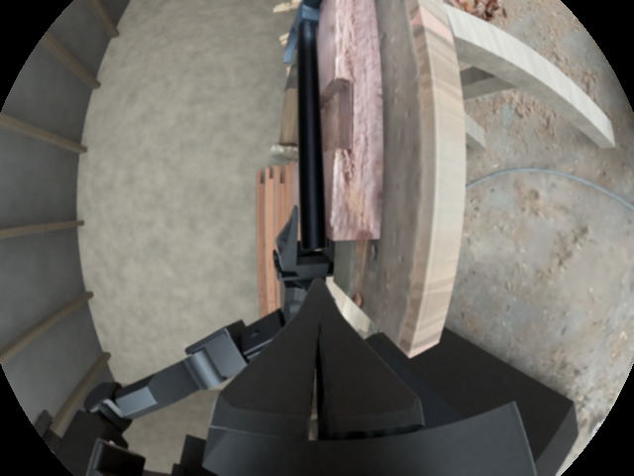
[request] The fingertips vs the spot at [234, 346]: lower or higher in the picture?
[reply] Higher.
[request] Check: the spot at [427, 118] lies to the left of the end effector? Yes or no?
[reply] No.
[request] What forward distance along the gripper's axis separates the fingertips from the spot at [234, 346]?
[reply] About 146 mm.
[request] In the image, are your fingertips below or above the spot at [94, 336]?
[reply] Above.
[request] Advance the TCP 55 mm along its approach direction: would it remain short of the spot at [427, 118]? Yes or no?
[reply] Yes.
